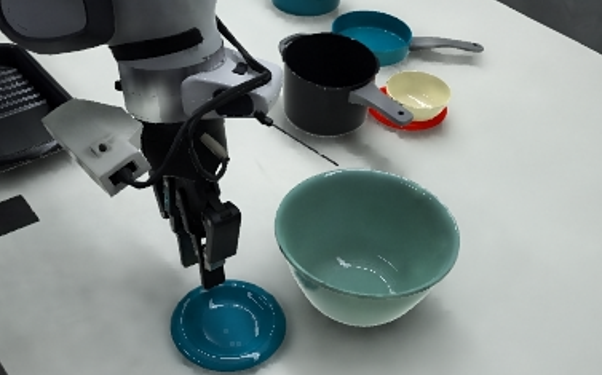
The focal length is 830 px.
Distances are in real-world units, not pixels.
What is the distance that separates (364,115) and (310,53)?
10.8 centimetres

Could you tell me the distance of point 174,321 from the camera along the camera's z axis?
2.478 ft

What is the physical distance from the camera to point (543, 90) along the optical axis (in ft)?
3.66

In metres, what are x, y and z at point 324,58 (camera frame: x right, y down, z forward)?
(0.030, -0.164, 1.044)

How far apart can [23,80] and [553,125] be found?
67.7cm

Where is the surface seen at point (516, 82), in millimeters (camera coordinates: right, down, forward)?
(293, -143, 1126)

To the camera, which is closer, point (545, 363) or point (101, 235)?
point (545, 363)

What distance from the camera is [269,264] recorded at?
83.4 centimetres

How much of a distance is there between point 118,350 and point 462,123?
52.4 cm

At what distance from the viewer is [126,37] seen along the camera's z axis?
62.7cm

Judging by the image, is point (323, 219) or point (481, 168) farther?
point (481, 168)

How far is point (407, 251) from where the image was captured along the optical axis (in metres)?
0.82

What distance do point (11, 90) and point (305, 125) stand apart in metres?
0.38

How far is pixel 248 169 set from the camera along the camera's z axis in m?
0.95

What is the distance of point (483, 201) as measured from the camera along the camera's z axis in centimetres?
92.9

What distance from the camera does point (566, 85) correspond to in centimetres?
112.8
